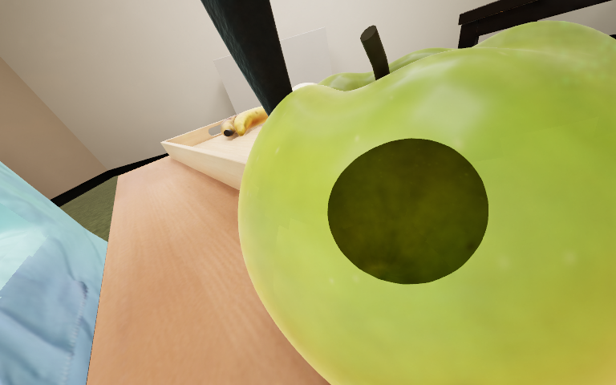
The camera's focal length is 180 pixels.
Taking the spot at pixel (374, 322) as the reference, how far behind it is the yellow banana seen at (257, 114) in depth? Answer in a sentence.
From the camera, the yellow banana seen at (257, 114) is more distant than the spot at pixel (374, 322) by 0.402 m.
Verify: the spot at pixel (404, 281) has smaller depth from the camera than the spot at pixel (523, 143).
no
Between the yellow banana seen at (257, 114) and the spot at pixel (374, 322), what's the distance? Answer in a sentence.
Taking depth into account, the yellow banana seen at (257, 114) and the spot at pixel (374, 322) are 0.464 m apart.
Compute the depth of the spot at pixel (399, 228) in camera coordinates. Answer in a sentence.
The camera depth at the spot at pixel (399, 228) is 0.086 m.
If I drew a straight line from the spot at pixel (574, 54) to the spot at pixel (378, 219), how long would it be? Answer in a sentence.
Between the spot at pixel (574, 54) and the spot at pixel (378, 219), the distance is 0.079 m.
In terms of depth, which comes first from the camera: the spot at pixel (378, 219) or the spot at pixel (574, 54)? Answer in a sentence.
Depth-wise, of the spot at pixel (378, 219) and the spot at pixel (574, 54), the nearer is the spot at pixel (574, 54).
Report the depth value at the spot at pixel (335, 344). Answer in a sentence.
The spot at pixel (335, 344) is at a depth of 0.019 m.
